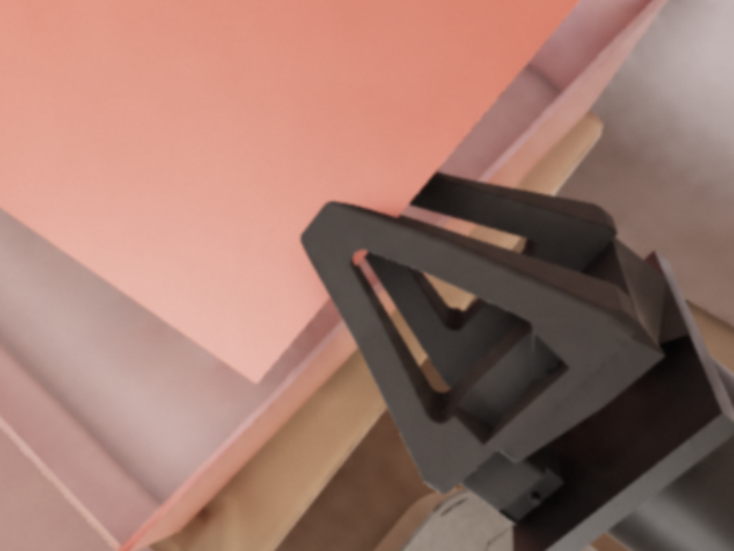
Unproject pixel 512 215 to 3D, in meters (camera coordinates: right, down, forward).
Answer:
(0.040, -0.016, 0.270)

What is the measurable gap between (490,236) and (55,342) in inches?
8.78

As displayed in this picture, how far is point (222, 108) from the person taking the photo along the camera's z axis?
23.0 cm

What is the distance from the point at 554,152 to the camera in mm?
480

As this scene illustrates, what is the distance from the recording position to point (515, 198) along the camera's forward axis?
0.882 feet

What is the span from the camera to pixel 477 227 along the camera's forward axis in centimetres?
46.9

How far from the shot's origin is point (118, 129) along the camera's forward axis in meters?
0.234

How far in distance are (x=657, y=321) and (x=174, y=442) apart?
0.842 ft

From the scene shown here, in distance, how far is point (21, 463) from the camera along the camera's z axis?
427mm

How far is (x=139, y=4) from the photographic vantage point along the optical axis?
222mm

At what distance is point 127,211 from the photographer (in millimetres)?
243

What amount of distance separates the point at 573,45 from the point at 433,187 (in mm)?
208

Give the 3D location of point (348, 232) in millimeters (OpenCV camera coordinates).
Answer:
(-5, -10, 237)

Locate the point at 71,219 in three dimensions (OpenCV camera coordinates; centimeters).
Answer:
(-8.1, -1.5, 24.5)

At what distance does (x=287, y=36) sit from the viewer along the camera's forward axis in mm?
222
